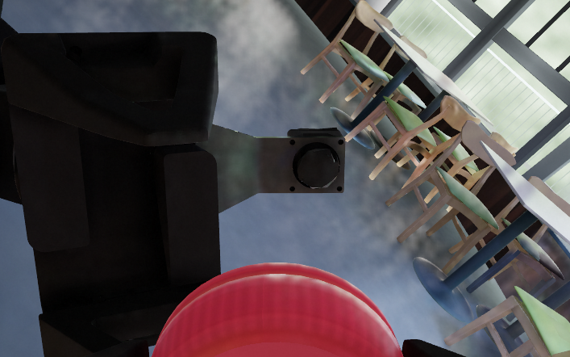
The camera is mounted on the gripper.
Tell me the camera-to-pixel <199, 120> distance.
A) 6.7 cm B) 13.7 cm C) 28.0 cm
B
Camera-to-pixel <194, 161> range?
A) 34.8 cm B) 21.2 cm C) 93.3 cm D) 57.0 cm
B
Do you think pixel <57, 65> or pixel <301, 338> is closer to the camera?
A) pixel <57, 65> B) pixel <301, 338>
B
